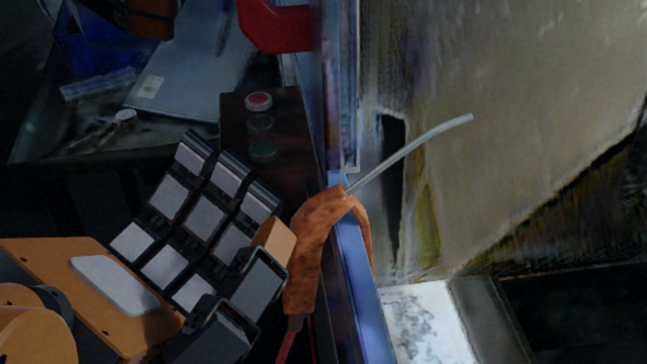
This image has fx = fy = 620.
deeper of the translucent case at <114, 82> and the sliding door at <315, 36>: the translucent case
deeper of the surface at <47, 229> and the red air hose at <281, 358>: the surface at <47, 229>
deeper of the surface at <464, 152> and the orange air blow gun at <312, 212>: the surface at <464, 152>
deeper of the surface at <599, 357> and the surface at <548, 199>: the surface at <599, 357>
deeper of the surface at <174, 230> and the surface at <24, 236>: the surface at <24, 236>
